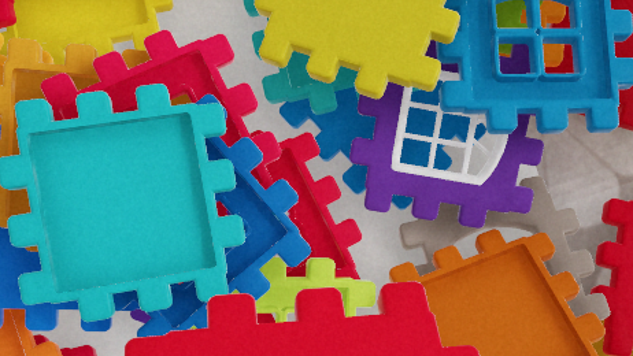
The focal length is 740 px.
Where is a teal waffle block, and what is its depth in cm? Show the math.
Location: (155, 169)
Edge pixels: (8, 219), (235, 180)
Size in the image = sqrt((235 - 8)^2 + (219 - 180)^2) = 230 px
Physical size: about 5.5 cm
Depth = focal length * physical size / size in the image = 740 * 5.5 / 230 = 17.7 cm
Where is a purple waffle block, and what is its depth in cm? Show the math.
Location: (456, 189)
Edge pixels: (352, 141), (519, 169)
Size in the image = sqrt((519 - 352)^2 + (169 - 141)^2) = 169 px
Physical size: about 5.0 cm
Depth = focal length * physical size / size in the image = 740 * 5.0 / 169 = 21.9 cm
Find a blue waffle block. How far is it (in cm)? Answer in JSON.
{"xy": [552, 92], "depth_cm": 20.5}
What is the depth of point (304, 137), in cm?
21.8
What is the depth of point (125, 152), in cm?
18.4
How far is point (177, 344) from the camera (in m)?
0.113
